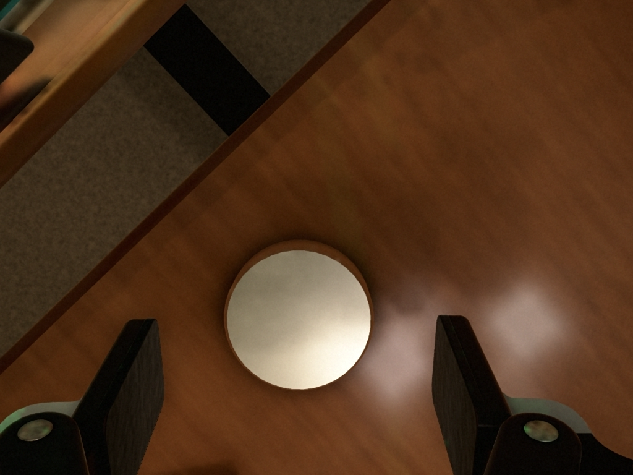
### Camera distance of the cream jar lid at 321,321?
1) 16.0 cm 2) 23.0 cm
1)

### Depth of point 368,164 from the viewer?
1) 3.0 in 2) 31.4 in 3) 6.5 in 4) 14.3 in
3)

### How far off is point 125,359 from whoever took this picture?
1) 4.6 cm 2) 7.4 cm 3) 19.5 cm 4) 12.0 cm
4)

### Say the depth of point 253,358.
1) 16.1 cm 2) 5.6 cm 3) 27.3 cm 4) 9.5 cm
1)

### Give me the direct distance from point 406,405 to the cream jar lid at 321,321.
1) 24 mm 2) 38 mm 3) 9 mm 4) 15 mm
2)

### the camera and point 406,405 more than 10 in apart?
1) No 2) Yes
1)

